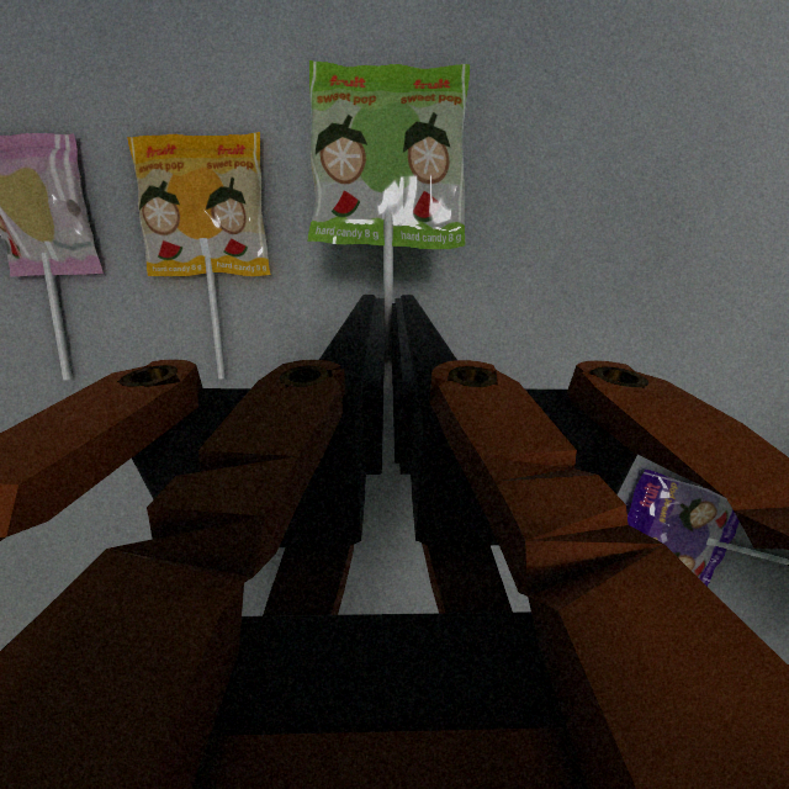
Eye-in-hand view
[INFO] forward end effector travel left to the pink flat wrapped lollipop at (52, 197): 58 mm
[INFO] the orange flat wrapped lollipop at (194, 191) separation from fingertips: 113 mm
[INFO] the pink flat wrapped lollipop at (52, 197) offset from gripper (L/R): left by 146 mm
